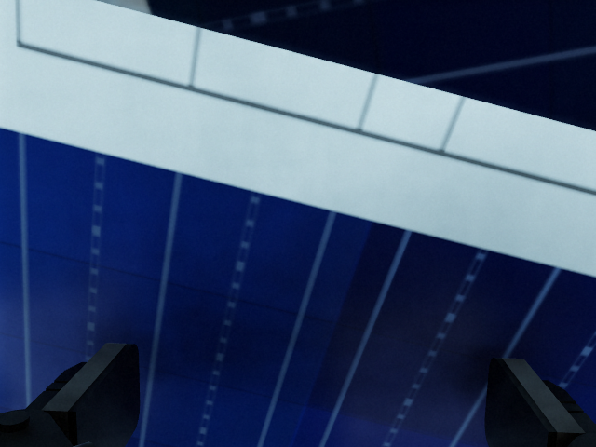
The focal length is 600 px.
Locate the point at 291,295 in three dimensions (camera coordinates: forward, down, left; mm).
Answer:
(147, 18, 1)

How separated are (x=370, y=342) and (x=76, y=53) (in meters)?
0.10

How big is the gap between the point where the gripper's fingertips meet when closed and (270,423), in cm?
3.0

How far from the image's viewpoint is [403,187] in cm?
12.8

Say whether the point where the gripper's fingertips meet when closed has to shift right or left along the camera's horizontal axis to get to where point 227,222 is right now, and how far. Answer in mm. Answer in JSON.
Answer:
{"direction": "left", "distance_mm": 20}

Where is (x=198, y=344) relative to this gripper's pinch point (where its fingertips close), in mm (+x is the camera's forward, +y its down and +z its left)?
(6, -7, 30)

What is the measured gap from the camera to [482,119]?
0.388 ft

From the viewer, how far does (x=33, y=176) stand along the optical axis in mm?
136

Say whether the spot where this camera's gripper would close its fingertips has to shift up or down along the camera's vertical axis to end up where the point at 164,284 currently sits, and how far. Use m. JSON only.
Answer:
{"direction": "up", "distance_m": 0.024}

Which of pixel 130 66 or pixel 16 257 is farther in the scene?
pixel 16 257

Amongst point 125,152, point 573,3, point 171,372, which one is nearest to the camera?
point 573,3

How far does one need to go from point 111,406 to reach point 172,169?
0.174 feet

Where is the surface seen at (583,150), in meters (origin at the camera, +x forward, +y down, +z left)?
(0.120, -0.015, -0.057)

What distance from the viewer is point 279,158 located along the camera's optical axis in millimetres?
127

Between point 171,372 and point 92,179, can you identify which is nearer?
point 92,179

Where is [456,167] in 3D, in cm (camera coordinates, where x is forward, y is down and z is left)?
(12.4, -1.2, -3.3)

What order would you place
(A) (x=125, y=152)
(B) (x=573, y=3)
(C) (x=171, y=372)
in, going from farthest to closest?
(C) (x=171, y=372) → (A) (x=125, y=152) → (B) (x=573, y=3)

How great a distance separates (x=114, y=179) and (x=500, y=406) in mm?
101

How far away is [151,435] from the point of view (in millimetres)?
181

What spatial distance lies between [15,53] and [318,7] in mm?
62

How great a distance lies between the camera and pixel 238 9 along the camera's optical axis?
0.370ft

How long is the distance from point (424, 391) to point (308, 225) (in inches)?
2.35

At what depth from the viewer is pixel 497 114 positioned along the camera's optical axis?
117 mm

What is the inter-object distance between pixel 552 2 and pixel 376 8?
0.03 metres

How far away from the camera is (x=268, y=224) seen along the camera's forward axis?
0.14 m

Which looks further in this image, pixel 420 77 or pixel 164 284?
pixel 164 284

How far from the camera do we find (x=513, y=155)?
0.400ft
